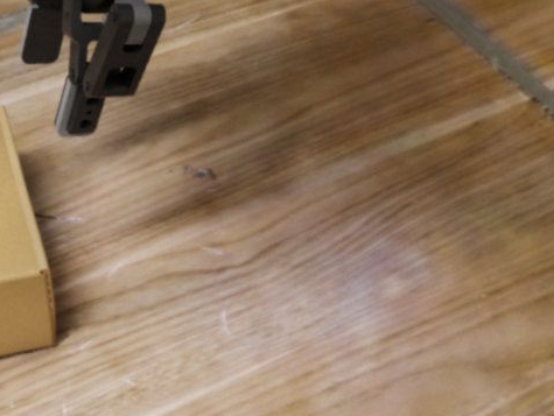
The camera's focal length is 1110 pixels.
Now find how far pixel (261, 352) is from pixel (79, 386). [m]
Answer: 0.109 m
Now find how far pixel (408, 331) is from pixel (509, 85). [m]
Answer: 0.256 m
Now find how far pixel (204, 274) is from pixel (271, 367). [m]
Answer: 0.080 m
